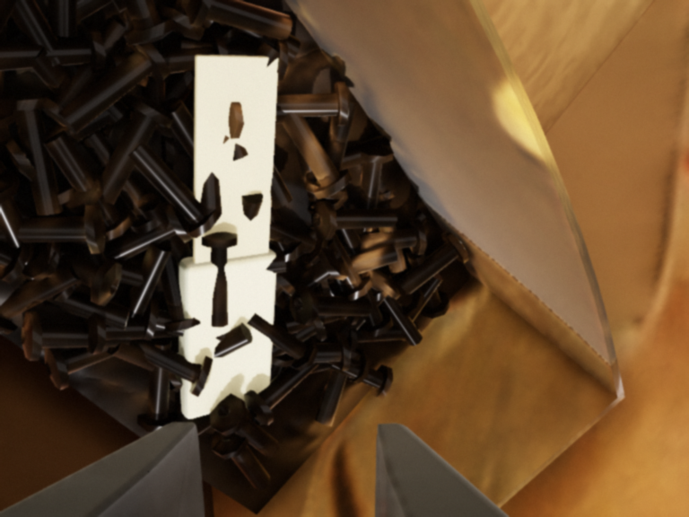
Q1. Tell me the distance from the viewpoint to point (351,373). Use cm. Tell me briefly.
A1. 21.0 cm, roughly.

Q2. Which has the lower depth value, point (455,365) or point (521,450)? Tell me briefly.
A2. Point (521,450) is closest.

Q3. Estimate, in the real 3D scene, the distance from point (455,365) to point (521,450). Use cm. Tell me briefly.
A3. It's about 3.7 cm.

Q4. From the camera's point of view, which is nearer: point (431,433) or point (47,278)? Tell me briefly.
A4. Point (47,278) is closer.

Q5. Is point (318,36) at less than 40 cm from the camera?
A5. yes

Q6. Let me check the distance from point (47,278) to point (382,56). Use cm. Tell me briefly.
A6. 8.7 cm or so.

Q7. Where along the depth axis is point (382,56), counting from the camera? Use cm. Tell me briefly.
A7. Around 15.3 cm.

